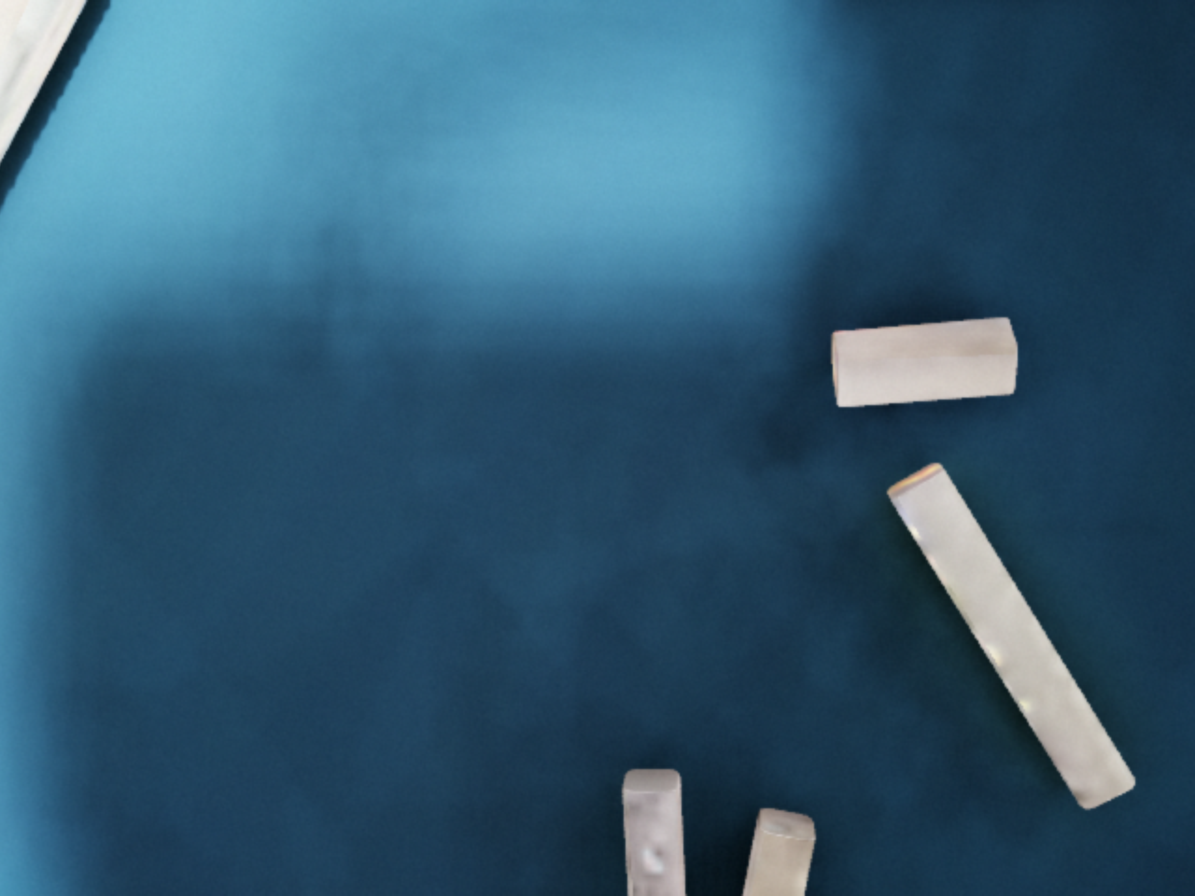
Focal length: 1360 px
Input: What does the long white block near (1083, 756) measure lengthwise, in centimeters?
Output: 2.5 centimeters
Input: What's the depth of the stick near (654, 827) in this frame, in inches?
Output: 3.6 inches
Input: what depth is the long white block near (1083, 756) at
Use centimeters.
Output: 8.6 centimeters
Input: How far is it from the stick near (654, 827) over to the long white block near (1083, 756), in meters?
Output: 0.028 meters
